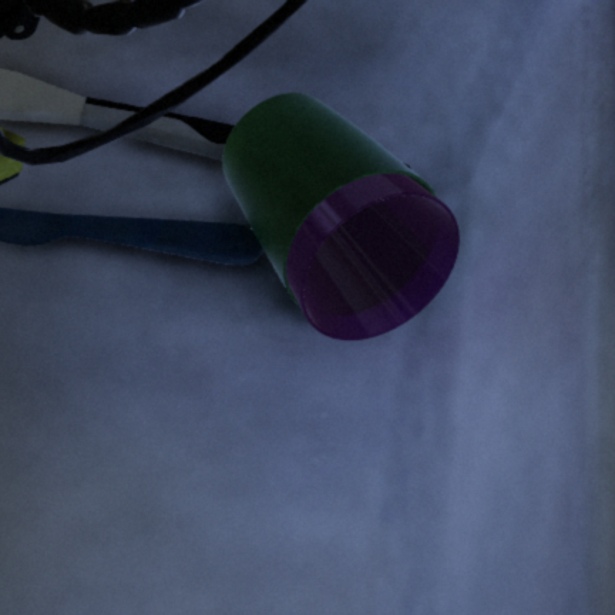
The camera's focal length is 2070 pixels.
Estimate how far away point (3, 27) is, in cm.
82.4
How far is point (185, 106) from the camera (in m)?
1.000
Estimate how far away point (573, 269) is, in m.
0.738
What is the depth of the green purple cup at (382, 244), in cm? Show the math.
Physical size ≈ 7.6 cm
Endpoints: (307, 320), (432, 195)
Size in the image = √((432 - 307)² + (320 - 195)²) = 177 px
Depth = focal length × physical size / size in the image = 2070 × 7.6 / 177 = 88.9 cm
